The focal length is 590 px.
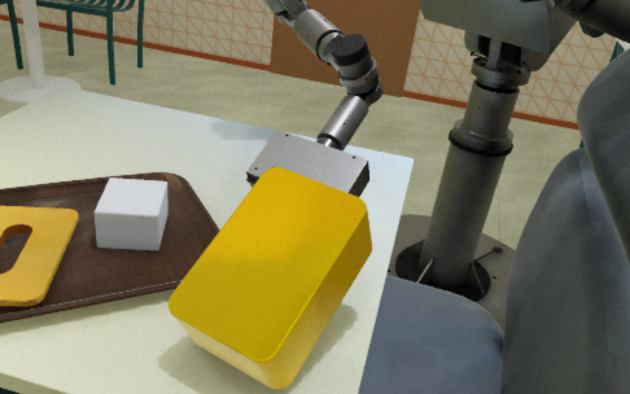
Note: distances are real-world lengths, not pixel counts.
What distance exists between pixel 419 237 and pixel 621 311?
1.02m

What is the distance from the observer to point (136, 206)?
2.571ft

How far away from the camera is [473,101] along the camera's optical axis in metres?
1.31

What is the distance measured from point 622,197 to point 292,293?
1.583ft

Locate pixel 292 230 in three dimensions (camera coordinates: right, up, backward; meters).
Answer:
(-0.025, -0.036, -0.629)

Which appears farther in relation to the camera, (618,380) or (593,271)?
(593,271)

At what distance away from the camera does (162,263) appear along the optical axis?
77.6 cm

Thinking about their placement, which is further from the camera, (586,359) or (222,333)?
(586,359)

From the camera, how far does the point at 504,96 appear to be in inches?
50.32

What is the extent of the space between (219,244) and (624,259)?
527 mm

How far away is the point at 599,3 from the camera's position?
71.1cm

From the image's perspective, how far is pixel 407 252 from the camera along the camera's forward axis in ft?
5.31

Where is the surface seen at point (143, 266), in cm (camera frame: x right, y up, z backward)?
(-22.8, -9.2, -76.6)

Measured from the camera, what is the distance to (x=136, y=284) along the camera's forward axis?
73.1cm

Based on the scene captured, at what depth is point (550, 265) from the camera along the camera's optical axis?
3.160ft

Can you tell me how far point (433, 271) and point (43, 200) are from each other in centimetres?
96.5

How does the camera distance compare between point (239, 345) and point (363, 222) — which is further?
point (363, 222)
